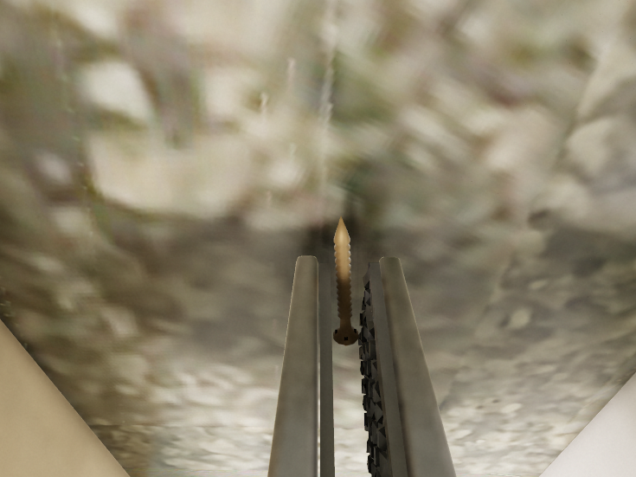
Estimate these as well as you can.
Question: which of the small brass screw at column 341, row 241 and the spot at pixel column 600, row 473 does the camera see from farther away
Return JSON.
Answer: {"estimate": "spot at pixel column 600, row 473"}

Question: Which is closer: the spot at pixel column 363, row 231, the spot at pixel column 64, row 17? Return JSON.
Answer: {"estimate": "spot at pixel column 64, row 17"}

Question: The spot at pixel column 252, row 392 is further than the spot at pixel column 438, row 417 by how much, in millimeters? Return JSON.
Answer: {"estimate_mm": 87}

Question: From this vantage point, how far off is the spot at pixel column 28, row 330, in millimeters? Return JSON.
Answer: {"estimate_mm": 131}

